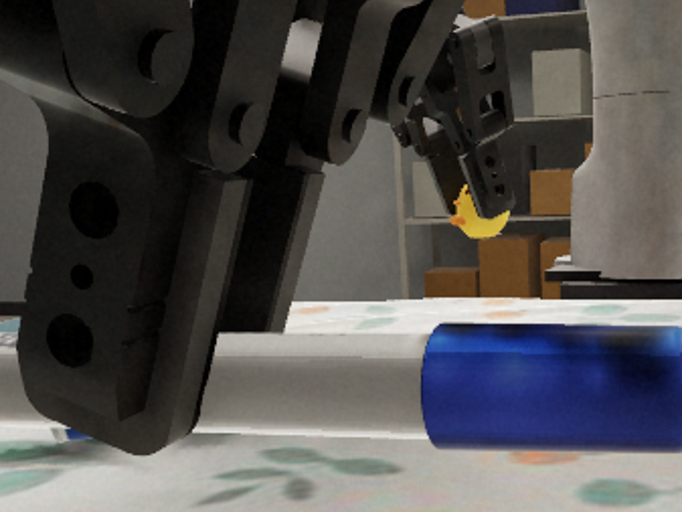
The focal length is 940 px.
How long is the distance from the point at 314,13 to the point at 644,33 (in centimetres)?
58.5

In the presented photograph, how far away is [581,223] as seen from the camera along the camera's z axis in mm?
747

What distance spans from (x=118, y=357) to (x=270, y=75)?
0.120ft

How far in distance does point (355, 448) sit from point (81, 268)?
22.2 centimetres

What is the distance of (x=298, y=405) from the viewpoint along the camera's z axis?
4.72 inches

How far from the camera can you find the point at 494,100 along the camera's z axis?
1.574 feet

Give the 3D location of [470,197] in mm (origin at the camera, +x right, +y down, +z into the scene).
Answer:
(72, -33, 519)

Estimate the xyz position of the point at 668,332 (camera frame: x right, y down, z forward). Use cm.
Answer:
(3.8, 0.9, 10.4)

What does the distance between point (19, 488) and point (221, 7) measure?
0.823ft

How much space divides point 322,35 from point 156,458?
23.6cm

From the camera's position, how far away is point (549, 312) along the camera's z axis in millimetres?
575

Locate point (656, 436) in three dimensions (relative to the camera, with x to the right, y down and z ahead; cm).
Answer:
(3.6, 2.0, 10.2)

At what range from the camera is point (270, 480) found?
0.299 metres

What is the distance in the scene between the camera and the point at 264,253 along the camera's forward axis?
0.441 ft

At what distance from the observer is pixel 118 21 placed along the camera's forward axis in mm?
85

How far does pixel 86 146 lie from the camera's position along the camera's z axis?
0.110m

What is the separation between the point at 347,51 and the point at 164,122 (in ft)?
0.106

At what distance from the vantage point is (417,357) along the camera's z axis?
11.4 cm
